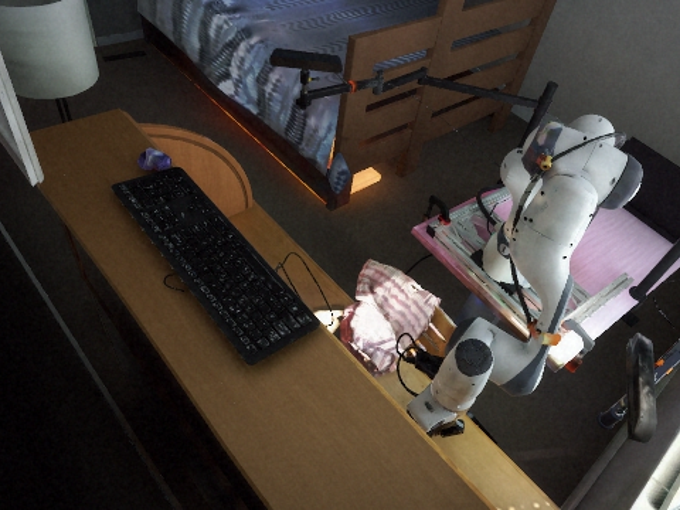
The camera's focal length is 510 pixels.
Which is further into the scene, the spot at (x=159, y=162) or the spot at (x=404, y=112)? Format: JSON
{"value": "spot at (x=404, y=112)"}
which is nearer, the black keyboard near (x=184, y=210) or the spot at (x=590, y=344)
Format: JSON
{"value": "black keyboard near (x=184, y=210)"}
please estimate depth for the spot at (x=446, y=318)
(in mm) Format: JSON
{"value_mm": 1337}
please estimate depth for the spot at (x=271, y=291)
(in mm) Format: JSON
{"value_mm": 847}
how far away is the black keyboard near (x=184, y=210) from the spot at (x=590, y=344)
(in mm) Format: JSON
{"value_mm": 1061}
